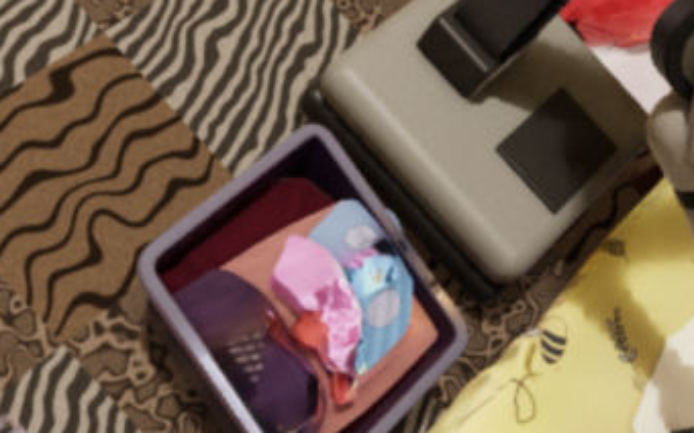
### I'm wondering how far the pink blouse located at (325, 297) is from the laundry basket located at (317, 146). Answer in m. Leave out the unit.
0.26

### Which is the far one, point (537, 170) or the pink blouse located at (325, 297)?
point (537, 170)

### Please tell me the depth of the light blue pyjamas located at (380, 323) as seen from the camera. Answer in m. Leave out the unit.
1.20

